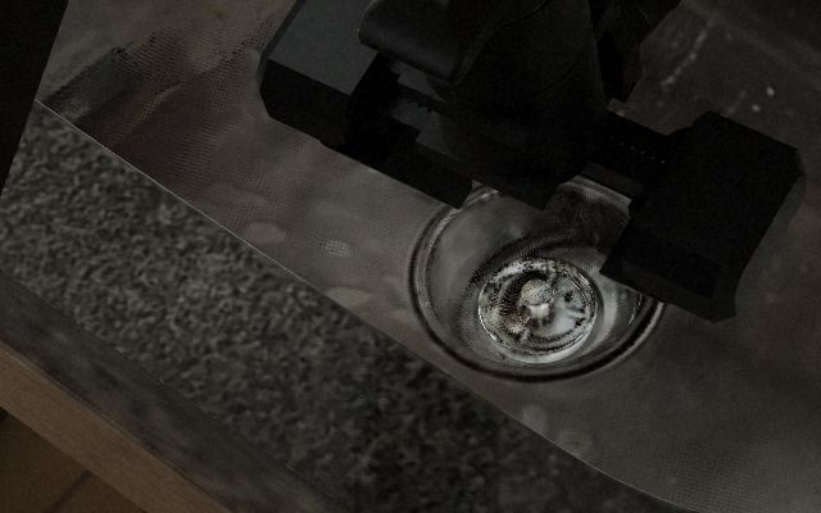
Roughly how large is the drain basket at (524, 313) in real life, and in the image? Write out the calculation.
Physical span ~ 4.5 cm
Opposite edges: (477, 309), (597, 309)
Apparent span = 597 - 477 = 120 px
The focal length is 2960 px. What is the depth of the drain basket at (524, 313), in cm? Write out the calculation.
Distance = focal length * physical span / apparent span = 2960 * 4.5 / 120 = 111.0 cm
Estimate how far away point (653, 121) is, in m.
1.123
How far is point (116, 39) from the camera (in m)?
1.147
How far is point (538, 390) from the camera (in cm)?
106.1
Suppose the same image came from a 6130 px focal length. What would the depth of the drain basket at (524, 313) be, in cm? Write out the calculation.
Distance = focal length * physical span / apparent span = 6130 * 4.5 / 120 = 229.9 cm
